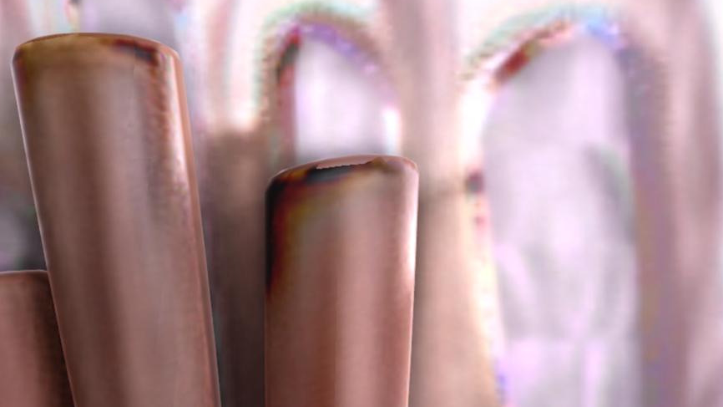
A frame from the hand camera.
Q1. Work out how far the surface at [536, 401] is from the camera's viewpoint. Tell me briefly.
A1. From where the picture was taken, the surface at [536, 401] is about 3.9 in away.

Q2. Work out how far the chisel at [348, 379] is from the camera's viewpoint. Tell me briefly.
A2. From where the picture was taken, the chisel at [348, 379] is about 3.4 in away.

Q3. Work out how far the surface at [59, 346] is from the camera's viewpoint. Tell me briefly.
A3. From where the picture was taken, the surface at [59, 346] is about 4.1 in away.

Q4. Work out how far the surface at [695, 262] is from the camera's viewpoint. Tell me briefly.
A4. From where the picture was taken, the surface at [695, 262] is about 3.6 in away.

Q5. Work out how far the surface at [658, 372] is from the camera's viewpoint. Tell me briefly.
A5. From where the picture was taken, the surface at [658, 372] is about 3.7 in away.

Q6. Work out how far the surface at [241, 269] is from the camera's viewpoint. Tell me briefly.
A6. From where the picture was taken, the surface at [241, 269] is about 4.0 in away.

